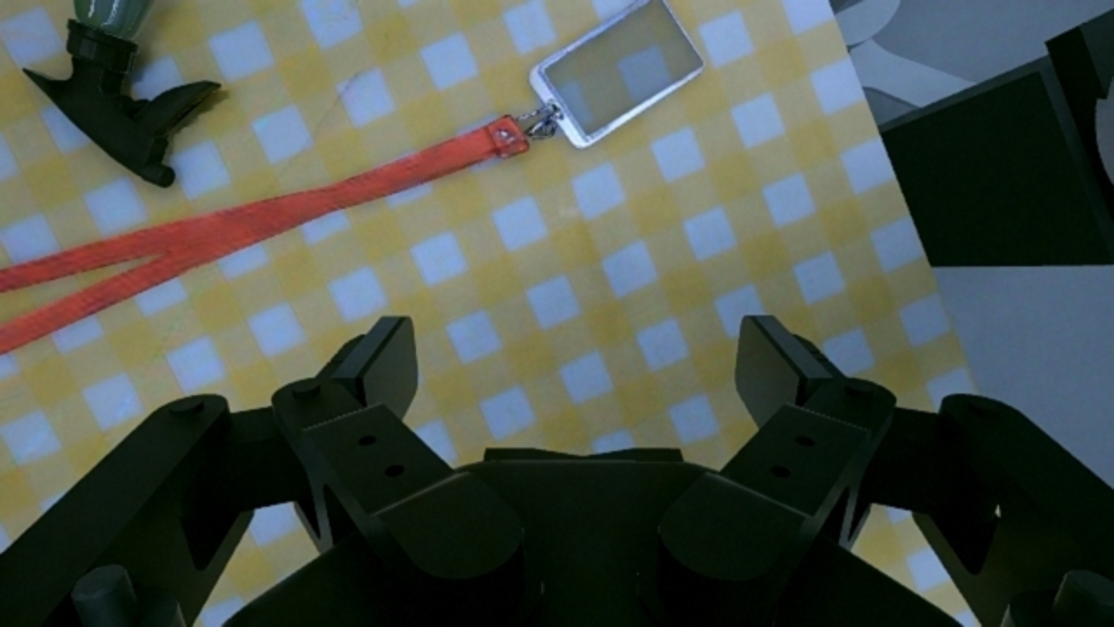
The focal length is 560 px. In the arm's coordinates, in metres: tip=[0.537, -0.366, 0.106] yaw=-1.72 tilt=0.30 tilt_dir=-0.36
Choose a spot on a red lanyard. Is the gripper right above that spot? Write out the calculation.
Red lanyard: pixel (570, 89)
Where the gripper would land: (549, 301)
Error right in the picture ≈ 0.013 m
Error up in the picture ≈ 0.131 m
Picture right, in the arm's axes = (cos(yaw), sin(yaw)) = (cos(-1.72), sin(-1.72)) = (-0.149, -0.989)
Picture up, in the arm's axes = (-sin(yaw), cos(yaw)) = (0.989, -0.149)
Move = error right * picture right + error up * picture up = 0.013 * (-0.149, -0.989) + 0.131 * (0.989, -0.149) = (0.128, -0.032) m
Goal = tip + move = (0.537, -0.366) + (0.128, -0.032) = (0.665, -0.398) m
Distance to move = sqrt(0.128^2 + (-0.032)^2) = 0.132 m
Lined up (within 0.02 m)? 0.132 >= 0.02, so no
